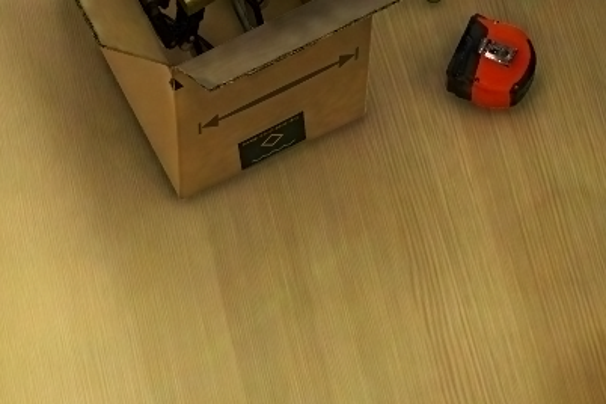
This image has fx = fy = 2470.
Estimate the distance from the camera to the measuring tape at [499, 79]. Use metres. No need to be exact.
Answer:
2.4
